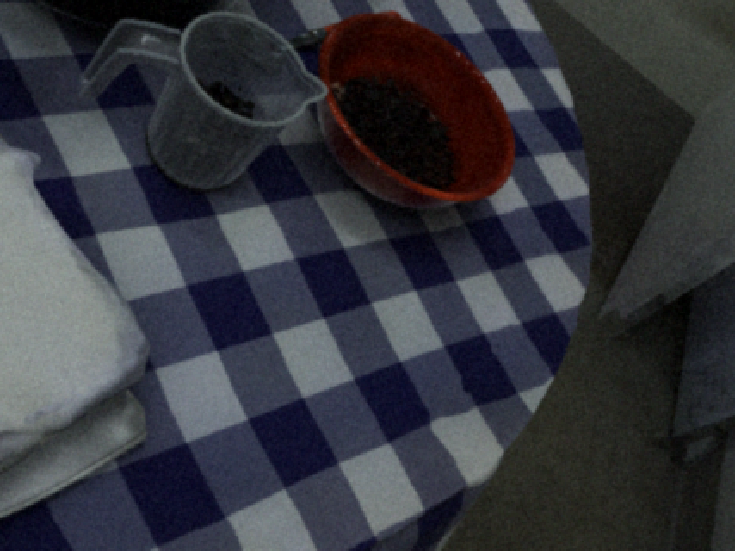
From this vantage point, how far off is the red bowl @ (486, 140)? Answer in a sentence.
The image puts the red bowl @ (486, 140) at a depth of 28.3 in.
From this vantage point, how far off is the spot at (636, 355)? Answer in a sentence.
The image puts the spot at (636, 355) at a depth of 77.0 in.
From this vantage point, how far off is the clear plastic cup @ (178, 131)? Answer in a sentence.
The image puts the clear plastic cup @ (178, 131) at a depth of 22.0 in.
From this vantage point, how far off is the spot at (100, 501)? Answer in a sentence.
The image puts the spot at (100, 501) at a depth of 18.5 in.
From this vantage point, how far off is the spot at (305, 266)? Answer in a sentence.
The image puts the spot at (305, 266) at a depth of 24.2 in.
From this vantage point, how far off is the spot at (574, 532)? Answer in a sentence.
The image puts the spot at (574, 532) at a depth of 64.1 in.
Estimate the distance that separates the clear plastic cup @ (178, 131) and the spot at (574, 532). Answer in a sentence.
Taking depth into account, the clear plastic cup @ (178, 131) and the spot at (574, 532) are 50.4 in apart.
